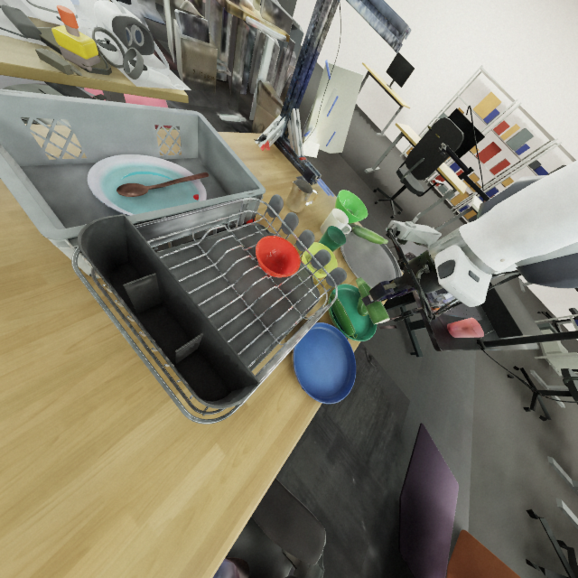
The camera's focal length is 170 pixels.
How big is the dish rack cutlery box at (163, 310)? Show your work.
Actual size: about 31.0 cm
Edges: (91, 221), (238, 403)
Size in the image = sqrt((238 - 91)^2 + (403 - 221)^2) = 234 px
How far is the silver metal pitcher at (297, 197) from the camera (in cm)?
59.2
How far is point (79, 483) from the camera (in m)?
0.227
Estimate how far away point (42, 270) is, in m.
0.297
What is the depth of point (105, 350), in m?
0.288
